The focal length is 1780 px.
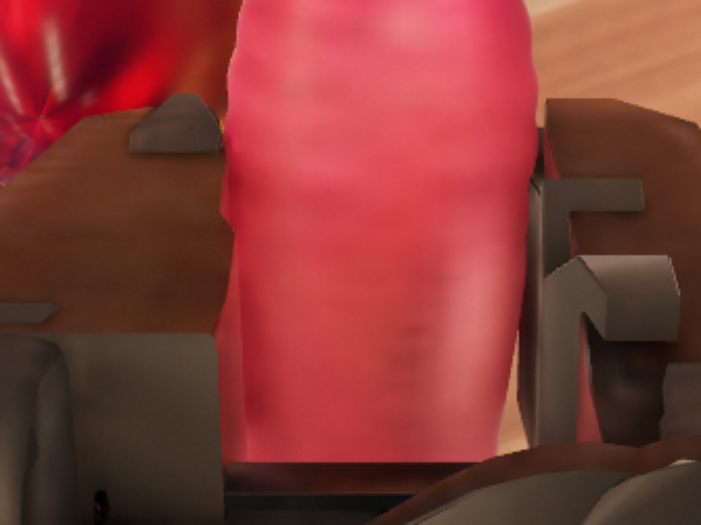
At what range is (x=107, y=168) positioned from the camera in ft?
0.392

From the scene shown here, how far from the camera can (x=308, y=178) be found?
121mm

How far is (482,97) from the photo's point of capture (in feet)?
0.390

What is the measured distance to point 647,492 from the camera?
0.079 meters

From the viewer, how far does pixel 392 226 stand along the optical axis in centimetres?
12.1

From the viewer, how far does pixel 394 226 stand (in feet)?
0.398

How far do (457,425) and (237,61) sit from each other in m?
0.031

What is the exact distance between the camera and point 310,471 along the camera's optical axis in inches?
3.95

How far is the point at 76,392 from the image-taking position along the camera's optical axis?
96mm

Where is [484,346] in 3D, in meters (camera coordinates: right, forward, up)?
(0.010, 0.127, -0.006)

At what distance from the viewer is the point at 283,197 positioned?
0.122m

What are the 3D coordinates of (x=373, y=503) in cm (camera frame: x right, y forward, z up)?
(0.1, 9.8, -1.3)

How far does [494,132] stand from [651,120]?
11 millimetres

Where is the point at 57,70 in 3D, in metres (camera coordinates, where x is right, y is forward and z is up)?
(-0.024, 0.144, 0.016)
